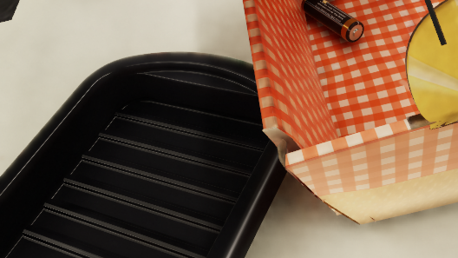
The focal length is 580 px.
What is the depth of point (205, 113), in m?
0.358
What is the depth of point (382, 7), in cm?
38.1
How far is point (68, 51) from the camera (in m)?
0.439
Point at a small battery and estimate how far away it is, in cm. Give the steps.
Location: (336, 16)
Opposite edges: (326, 26), (338, 8)
Size in pixels = sqrt((338 - 326)**2 + (26 - 8)**2) = 22 px
Real size ~ 1.4 cm
Depth = focal length * real size / size in pixels = 580 * 1.4 / 22 = 36.9 cm
